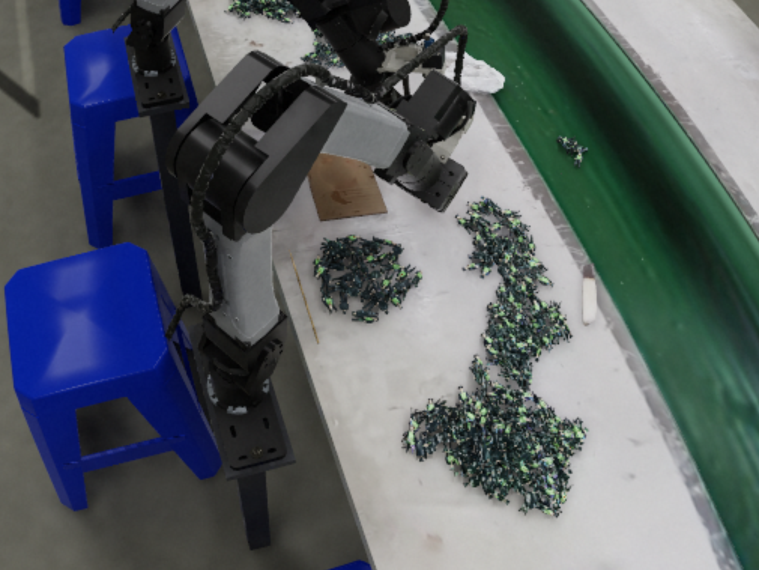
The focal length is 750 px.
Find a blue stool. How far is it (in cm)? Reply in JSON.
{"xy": [84, 331], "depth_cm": 124.7}
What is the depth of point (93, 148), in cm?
160.8
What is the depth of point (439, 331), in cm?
96.3
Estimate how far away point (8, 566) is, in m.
1.468
